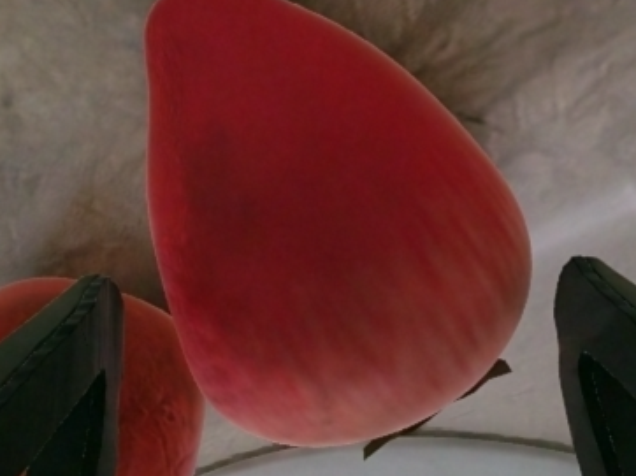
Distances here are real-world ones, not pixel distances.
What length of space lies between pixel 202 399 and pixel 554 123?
3.57 inches

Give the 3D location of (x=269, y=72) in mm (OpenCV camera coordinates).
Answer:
(-7, -23, 91)

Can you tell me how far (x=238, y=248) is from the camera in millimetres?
92

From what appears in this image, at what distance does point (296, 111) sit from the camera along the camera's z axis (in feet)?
0.294

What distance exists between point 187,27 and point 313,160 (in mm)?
27

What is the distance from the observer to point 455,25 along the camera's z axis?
0.115 m

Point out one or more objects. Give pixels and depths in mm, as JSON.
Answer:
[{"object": "red strawberry", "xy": [338, 322], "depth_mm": 90}]

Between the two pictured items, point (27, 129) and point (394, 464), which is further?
point (394, 464)

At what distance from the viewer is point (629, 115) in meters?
0.120

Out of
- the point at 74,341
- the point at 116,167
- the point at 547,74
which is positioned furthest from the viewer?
the point at 116,167

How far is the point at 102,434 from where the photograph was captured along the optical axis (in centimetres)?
9.0

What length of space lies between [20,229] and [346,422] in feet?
0.309

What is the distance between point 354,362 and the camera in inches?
3.57

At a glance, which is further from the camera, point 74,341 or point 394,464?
point 394,464

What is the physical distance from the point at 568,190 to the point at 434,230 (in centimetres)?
5.3

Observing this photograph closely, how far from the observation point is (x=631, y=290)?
0.276 ft

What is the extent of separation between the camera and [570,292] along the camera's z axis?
0.309 feet

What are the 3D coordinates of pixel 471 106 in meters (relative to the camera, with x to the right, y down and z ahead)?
(0.029, -0.025, 0.123)
